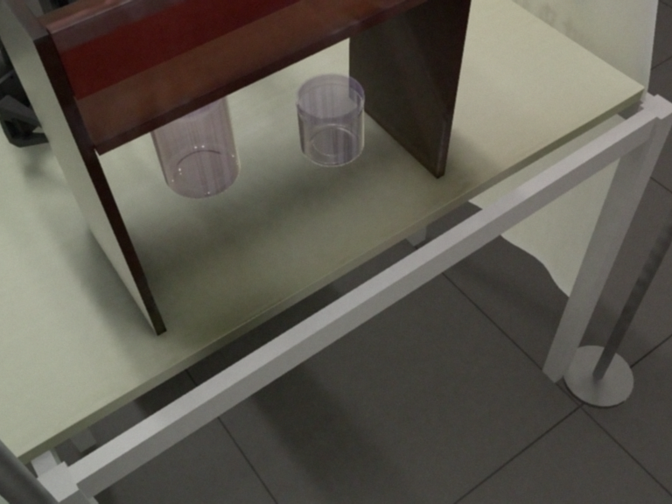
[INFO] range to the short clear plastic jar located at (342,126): 88.5 centimetres
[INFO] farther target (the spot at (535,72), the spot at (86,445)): the spot at (86,445)
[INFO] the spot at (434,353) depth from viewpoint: 161.5 centimetres
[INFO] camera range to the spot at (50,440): 73.1 centimetres
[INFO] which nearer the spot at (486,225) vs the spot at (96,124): the spot at (96,124)
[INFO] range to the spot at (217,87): 61.1 centimetres
